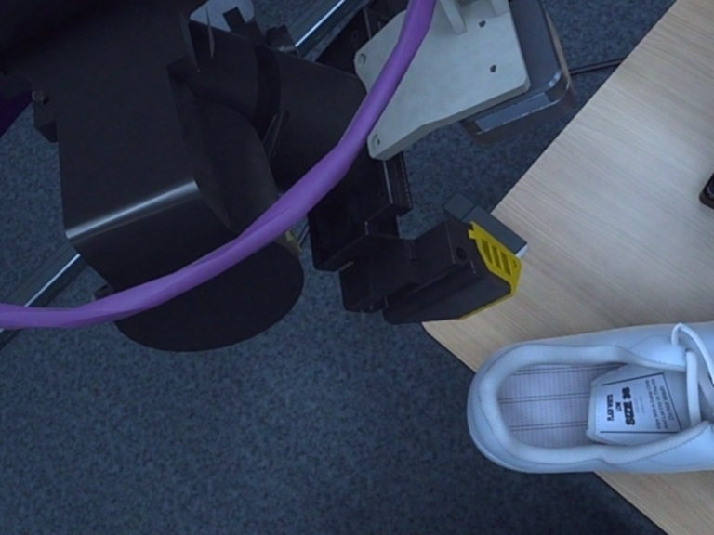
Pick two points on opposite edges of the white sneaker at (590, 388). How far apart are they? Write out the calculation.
True span ≈ 8.2 cm
Opposite edges: (590, 332), (590, 470)
Span in pixels = 470 - 332 = 138 px
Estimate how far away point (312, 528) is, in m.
1.068
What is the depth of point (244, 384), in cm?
115.7
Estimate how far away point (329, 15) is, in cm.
128.4
